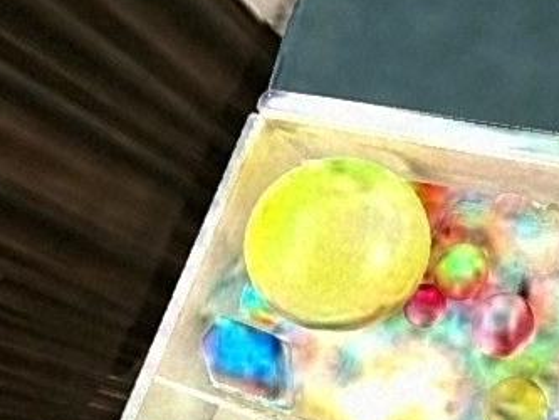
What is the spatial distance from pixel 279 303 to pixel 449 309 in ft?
0.163

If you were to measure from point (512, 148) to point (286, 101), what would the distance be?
0.067 m

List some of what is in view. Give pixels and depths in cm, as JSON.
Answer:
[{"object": "small pink ball", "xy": [511, 325], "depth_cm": 29.3}, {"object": "small blue block", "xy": [229, 355], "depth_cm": 31.6}, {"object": "small green ball", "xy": [465, 269], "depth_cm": 30.3}]

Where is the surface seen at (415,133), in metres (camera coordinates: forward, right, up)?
(0.302, 0.036, 0.020)

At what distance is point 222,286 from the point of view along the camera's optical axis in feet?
1.093

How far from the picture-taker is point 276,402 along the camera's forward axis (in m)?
0.309

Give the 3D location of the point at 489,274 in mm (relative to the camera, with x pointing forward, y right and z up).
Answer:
(304, 56, -17)

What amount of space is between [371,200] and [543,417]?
2.71 inches

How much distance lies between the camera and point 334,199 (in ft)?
0.920

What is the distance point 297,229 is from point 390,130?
44 mm

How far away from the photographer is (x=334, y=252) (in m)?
0.277

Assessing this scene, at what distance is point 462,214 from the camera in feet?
1.024

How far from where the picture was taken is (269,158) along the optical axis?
33.5cm

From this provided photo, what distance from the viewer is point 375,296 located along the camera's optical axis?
0.284 m

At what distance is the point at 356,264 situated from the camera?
0.913 feet
